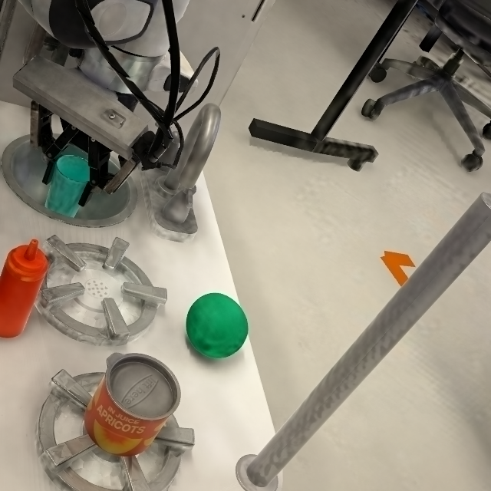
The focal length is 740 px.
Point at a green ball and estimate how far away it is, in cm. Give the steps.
Pixel: (228, 333)
Opposite edges: (193, 303), (239, 349)
Size in pixels = sqrt((239 - 193)^2 + (349 - 303)^2) = 65 px
Actual size: about 6.7 cm
Depth = focal length * actual size / size in pixels = 740 * 6.7 / 65 = 76.3 cm
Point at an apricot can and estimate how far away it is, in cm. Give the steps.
Pixel: (119, 434)
Opposite edges: (89, 403), (151, 442)
Size in pixels = sqrt((151 - 89)^2 + (442 - 403)^2) = 73 px
Actual size: about 6.2 cm
Depth = focal length * actual size / size in pixels = 740 * 6.2 / 73 = 62.8 cm
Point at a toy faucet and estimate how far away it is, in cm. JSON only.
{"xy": [195, 157], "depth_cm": 79.4}
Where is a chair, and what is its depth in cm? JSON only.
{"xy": [401, 94], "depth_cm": 259.9}
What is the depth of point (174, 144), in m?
0.936
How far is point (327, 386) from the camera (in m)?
0.598
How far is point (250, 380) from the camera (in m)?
0.776
